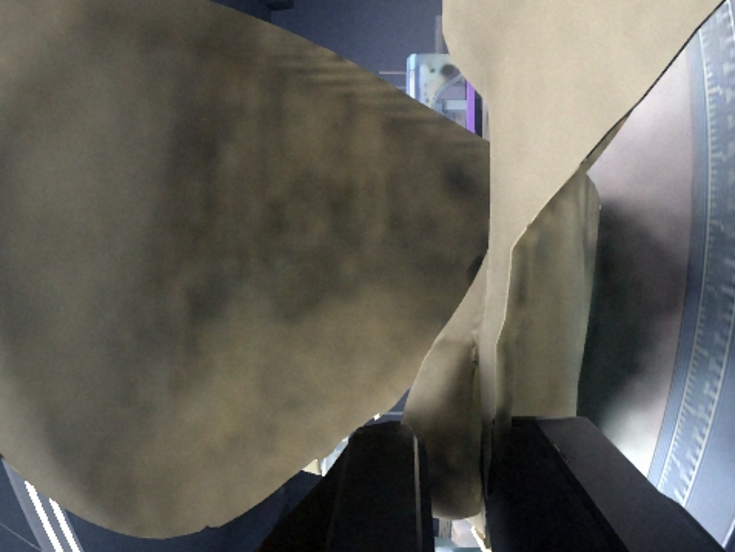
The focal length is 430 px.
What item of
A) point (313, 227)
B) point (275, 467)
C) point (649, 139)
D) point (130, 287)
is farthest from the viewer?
point (649, 139)

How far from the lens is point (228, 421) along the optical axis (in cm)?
9.6

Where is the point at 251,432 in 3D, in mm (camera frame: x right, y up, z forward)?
(-31, -41, 106)

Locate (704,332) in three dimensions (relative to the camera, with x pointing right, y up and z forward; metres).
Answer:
(0.129, -0.024, 0.130)

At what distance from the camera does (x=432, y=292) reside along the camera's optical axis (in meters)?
0.151

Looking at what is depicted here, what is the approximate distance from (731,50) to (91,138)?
18.3 centimetres

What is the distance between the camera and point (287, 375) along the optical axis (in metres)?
0.108

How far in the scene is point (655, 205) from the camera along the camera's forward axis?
175 millimetres

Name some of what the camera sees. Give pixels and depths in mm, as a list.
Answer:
- cream cloth garment (204, 182): 65 mm

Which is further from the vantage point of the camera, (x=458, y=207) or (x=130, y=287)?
(x=458, y=207)

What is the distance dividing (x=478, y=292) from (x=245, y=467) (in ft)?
0.278

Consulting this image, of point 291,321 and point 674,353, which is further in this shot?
point 674,353

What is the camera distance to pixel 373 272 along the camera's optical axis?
0.120 meters

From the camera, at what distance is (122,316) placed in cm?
6.8

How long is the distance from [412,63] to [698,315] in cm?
105.9

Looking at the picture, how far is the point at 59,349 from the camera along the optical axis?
6.4 centimetres

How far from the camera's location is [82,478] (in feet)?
0.248

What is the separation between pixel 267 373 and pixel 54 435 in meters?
0.052
